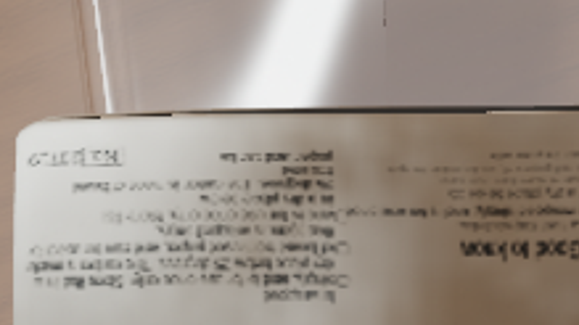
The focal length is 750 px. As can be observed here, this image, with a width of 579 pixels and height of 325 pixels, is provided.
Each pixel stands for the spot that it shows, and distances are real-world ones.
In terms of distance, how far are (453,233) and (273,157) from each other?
0.070ft

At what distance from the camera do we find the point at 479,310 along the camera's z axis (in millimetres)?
79

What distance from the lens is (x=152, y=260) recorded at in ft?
0.281

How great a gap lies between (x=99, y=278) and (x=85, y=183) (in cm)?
1.1

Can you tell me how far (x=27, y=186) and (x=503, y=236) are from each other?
53 millimetres

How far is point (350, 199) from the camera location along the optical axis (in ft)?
0.268

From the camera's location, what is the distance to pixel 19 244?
88 mm

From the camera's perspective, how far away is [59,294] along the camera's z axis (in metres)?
0.087

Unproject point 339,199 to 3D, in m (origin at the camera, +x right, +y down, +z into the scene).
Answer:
(0.005, 0.004, 0.082)

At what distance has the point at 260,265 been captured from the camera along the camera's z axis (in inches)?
3.29

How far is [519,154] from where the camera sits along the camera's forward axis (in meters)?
0.078

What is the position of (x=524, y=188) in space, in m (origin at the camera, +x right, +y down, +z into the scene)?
(0.025, 0.003, 0.078)

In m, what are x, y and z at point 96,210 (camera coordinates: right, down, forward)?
(-0.021, 0.005, 0.087)

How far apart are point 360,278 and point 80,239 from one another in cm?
3.1

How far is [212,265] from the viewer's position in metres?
0.085

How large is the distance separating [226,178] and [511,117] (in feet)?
0.104

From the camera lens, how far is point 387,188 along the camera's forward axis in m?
0.081

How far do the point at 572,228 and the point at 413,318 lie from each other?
2.0 cm
